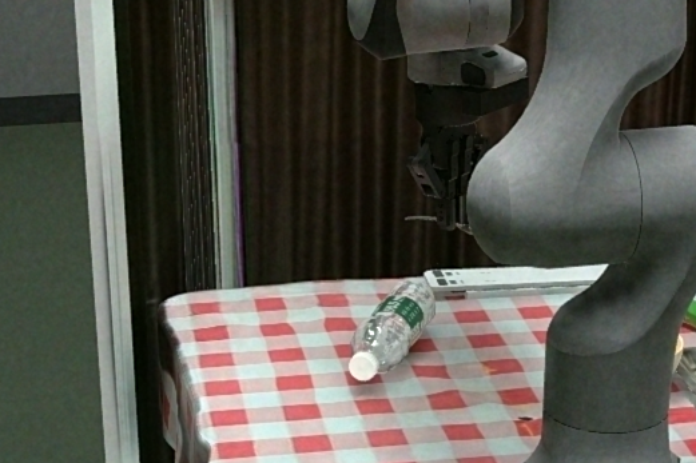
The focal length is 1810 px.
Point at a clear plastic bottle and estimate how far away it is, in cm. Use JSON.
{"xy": [405, 307], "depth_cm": 206.8}
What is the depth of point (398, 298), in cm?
208.4
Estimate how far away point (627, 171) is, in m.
1.459
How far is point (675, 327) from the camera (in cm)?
152.9
